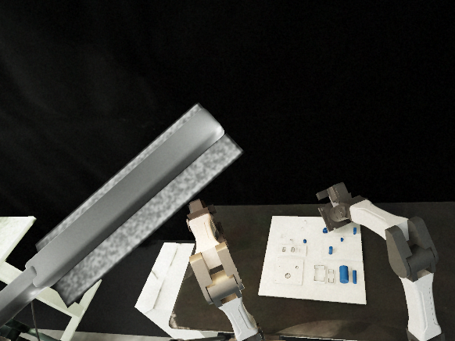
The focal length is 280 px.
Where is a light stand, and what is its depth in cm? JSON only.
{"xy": [119, 192], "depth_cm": 43.7}
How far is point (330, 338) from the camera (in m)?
0.908
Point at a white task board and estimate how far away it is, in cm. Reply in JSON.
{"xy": [291, 266], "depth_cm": 108.6}
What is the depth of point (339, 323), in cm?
93.4
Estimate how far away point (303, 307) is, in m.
0.987
